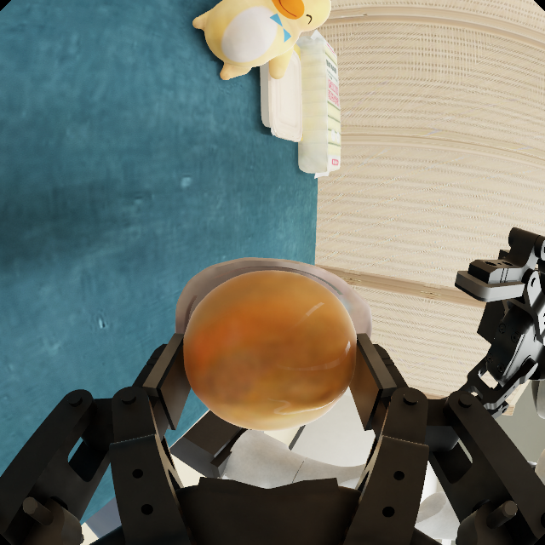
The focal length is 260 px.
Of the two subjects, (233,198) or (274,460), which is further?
(274,460)

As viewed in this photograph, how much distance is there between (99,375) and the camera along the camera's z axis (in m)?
0.201

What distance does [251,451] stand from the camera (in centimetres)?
43.8

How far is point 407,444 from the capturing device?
0.045 m

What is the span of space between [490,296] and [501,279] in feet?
0.046

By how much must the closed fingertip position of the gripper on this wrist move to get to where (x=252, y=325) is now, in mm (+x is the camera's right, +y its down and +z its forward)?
(-5, -18, -29)

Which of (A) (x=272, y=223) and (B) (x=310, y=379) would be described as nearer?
(B) (x=310, y=379)

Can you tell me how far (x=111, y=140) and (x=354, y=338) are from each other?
0.785 ft

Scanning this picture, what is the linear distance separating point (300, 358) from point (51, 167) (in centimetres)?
21.6

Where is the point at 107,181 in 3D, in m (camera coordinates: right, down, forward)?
(-0.144, -0.079, 0.187)

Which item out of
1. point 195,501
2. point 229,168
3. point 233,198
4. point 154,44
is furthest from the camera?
point 233,198

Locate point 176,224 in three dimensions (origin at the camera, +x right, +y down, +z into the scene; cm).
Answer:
(-10.6, -5.3, 27.2)

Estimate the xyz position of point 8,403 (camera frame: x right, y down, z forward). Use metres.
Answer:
(-0.215, 0.106, 0.112)

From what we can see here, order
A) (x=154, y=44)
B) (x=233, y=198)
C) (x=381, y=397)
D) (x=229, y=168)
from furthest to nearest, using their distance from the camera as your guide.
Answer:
1. (x=233, y=198)
2. (x=229, y=168)
3. (x=154, y=44)
4. (x=381, y=397)

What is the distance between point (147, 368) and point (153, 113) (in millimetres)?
242

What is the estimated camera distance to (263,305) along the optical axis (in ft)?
0.273

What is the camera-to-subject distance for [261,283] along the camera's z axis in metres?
0.090

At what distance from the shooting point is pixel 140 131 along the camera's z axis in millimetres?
202

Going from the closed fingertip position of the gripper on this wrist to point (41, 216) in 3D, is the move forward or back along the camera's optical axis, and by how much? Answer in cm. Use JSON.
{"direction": "forward", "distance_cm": 2.9}

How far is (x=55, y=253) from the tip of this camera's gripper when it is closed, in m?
0.184

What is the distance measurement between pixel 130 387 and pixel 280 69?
387 millimetres

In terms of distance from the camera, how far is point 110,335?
213 mm

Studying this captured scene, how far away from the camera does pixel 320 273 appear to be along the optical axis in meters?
0.105

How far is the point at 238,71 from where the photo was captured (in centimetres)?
26.6

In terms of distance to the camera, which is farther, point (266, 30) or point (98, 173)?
point (266, 30)

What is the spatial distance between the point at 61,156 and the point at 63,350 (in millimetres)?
161

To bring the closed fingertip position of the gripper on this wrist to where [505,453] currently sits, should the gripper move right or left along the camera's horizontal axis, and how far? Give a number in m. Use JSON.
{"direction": "right", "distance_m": 0.062}
